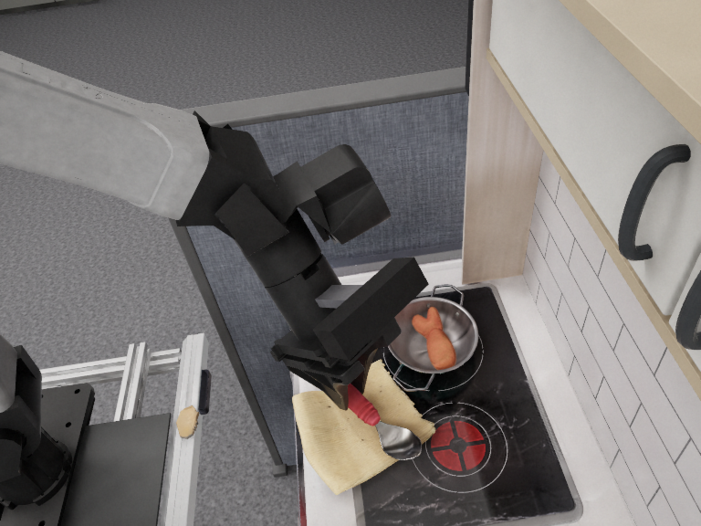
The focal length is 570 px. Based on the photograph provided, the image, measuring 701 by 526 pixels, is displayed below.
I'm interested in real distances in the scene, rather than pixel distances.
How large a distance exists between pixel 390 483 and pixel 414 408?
7.8cm

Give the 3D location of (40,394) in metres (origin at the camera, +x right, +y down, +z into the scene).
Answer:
(-0.270, 0.114, 0.500)

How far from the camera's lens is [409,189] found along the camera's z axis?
0.736m

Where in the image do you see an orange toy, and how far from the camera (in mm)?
[435,334], 603 mm

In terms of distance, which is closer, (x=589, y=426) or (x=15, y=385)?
(x=15, y=385)

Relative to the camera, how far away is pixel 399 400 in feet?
1.890

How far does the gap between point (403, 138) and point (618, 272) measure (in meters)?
0.318

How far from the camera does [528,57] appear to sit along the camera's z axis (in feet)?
1.289

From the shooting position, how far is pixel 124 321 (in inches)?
61.83

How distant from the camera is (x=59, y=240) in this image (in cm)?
184.9

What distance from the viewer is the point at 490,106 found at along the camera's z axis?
0.523 m

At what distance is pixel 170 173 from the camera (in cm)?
36.3

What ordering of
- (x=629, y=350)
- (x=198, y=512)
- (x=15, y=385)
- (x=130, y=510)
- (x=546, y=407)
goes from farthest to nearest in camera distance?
(x=198, y=512) → (x=546, y=407) → (x=130, y=510) → (x=15, y=385) → (x=629, y=350)

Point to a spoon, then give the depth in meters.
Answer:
(407, 447), 0.525 meters

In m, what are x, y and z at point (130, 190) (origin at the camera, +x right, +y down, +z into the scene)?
(-0.141, -0.046, 0.366)

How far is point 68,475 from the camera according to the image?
0.547 metres

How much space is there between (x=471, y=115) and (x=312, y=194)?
19.3 cm

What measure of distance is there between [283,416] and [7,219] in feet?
4.696

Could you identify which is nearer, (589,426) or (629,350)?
(629,350)
